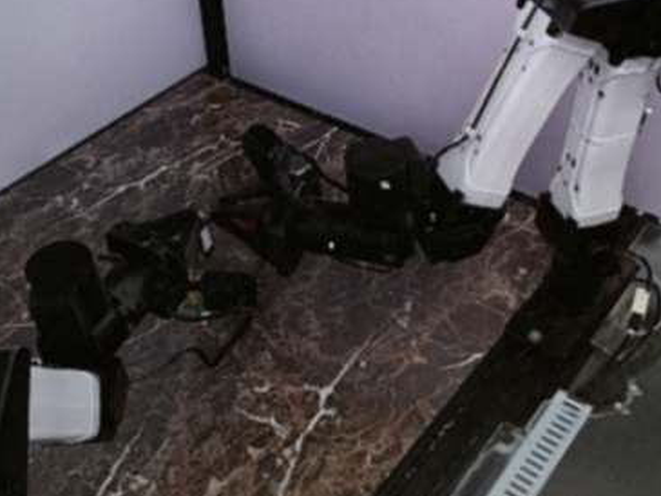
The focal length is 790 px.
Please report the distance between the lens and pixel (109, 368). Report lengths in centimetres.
67.3
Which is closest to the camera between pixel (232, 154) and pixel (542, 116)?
pixel (542, 116)
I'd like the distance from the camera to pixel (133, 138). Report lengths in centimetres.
122.7
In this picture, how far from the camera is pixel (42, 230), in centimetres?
107.0
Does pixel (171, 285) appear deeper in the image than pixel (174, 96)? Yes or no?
no
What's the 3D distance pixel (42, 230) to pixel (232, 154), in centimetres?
30.0
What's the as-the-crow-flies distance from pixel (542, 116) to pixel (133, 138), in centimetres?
72.3
